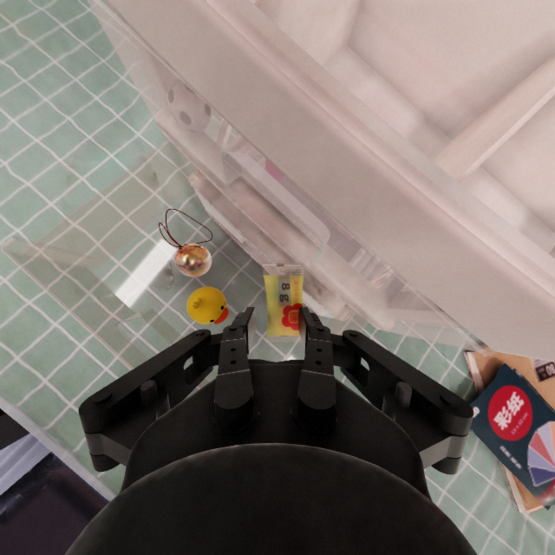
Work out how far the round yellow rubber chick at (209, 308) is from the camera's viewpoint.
13.9 cm
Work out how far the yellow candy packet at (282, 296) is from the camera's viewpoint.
16.2 cm
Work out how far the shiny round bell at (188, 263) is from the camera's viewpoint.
14.6 cm
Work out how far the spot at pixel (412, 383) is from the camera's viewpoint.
7.1 cm
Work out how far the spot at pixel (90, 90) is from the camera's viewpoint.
25.6 cm
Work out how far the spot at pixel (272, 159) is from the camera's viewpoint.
6.3 cm
